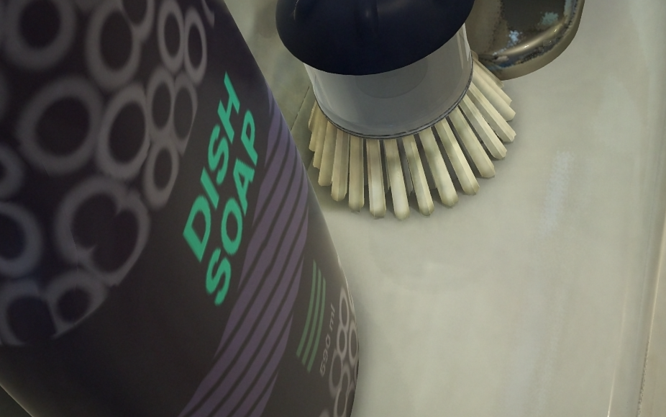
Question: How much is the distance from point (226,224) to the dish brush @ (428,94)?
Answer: 103 mm

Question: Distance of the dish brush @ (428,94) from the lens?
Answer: 248 mm

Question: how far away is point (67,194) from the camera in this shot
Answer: 120 mm

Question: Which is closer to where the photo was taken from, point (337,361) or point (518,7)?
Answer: point (337,361)

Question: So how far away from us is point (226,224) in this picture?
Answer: 165 mm

